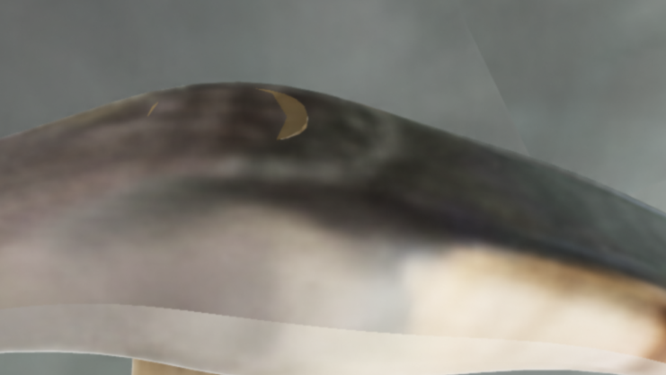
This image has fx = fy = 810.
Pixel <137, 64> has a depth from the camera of 6.0 in.
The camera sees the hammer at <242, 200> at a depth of 2.5 in.
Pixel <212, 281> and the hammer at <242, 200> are 0.3 in apart.
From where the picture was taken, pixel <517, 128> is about 6.6 in away.
